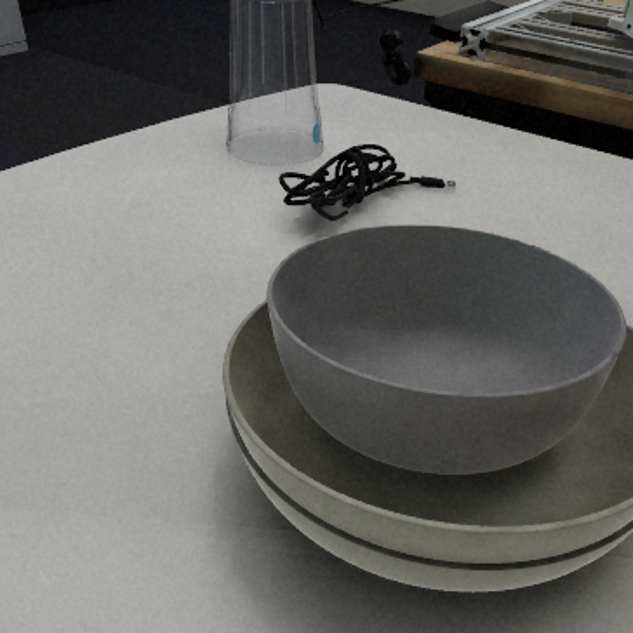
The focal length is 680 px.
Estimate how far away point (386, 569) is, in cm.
25.6
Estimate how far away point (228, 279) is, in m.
0.47
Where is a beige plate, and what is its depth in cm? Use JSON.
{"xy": [379, 557], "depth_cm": 25.0}
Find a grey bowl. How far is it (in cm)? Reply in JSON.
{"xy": [484, 341], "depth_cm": 39.9}
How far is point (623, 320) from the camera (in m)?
0.31
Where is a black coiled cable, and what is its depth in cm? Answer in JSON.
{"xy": [319, 178], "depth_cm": 56.1}
